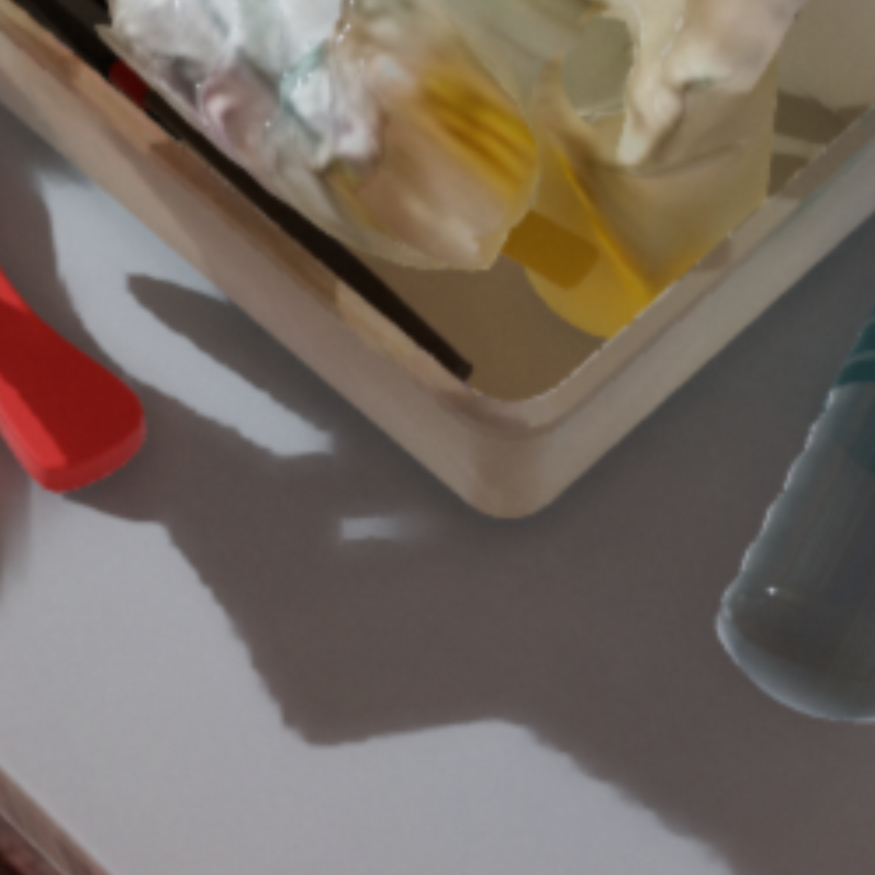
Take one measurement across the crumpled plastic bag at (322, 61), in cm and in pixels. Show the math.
Physical span ≈ 14.4 cm
Edges: (112, 21), (606, 115)
Span in the image = sqrt((606 - 112)^2 + (115 - 21)^2) = 503 px
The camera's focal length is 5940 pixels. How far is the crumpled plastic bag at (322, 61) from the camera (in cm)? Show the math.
Distance = focal length * physical span / span in the image = 5940 * 14.4 / 503 = 170.1 cm
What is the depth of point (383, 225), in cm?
157.5
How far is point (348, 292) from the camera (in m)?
1.573
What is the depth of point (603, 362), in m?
1.556
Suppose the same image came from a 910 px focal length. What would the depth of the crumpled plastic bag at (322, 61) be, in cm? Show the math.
Distance = focal length * physical span / span in the image = 910 * 14.4 / 503 = 26.1 cm
